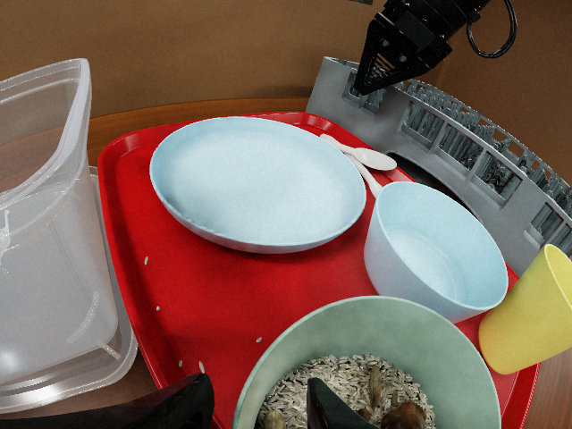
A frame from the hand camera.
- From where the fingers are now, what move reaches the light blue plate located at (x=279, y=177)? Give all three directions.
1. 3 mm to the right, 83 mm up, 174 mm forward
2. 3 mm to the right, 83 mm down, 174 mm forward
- 1.
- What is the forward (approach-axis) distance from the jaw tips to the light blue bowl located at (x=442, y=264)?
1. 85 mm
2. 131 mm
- 2.
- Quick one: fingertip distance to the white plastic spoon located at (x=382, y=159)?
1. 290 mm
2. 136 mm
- 1.
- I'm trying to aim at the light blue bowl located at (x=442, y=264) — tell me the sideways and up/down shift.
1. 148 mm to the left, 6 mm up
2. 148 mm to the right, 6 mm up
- 2.
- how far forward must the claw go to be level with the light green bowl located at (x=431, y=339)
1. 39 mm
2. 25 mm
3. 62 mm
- 1.
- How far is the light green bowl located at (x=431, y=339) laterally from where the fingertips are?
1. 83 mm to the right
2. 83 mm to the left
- 1.
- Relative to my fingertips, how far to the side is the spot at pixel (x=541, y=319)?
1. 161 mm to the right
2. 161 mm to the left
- 1.
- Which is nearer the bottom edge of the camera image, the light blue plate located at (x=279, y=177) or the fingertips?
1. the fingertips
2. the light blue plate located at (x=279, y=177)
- 1.
